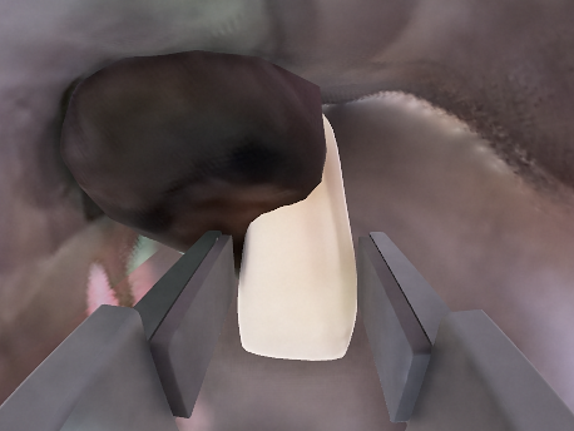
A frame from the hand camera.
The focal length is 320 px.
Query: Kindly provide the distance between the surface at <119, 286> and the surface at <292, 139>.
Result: about 0.075 meters
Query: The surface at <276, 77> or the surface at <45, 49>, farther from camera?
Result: the surface at <276, 77>
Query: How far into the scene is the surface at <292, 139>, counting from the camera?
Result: about 0.070 meters
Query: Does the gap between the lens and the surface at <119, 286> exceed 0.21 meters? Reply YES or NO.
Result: NO
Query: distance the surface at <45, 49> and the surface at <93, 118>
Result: about 0.029 meters
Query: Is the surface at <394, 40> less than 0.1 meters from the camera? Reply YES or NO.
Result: YES
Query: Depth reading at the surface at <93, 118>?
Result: about 0.071 meters
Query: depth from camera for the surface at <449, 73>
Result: about 0.063 meters
